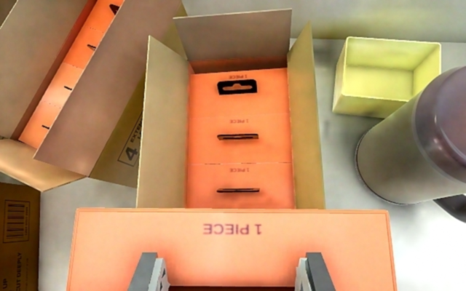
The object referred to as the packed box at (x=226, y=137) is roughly 108 mm long.
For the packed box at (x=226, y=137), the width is 52 mm.
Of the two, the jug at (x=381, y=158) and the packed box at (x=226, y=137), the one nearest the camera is the packed box.
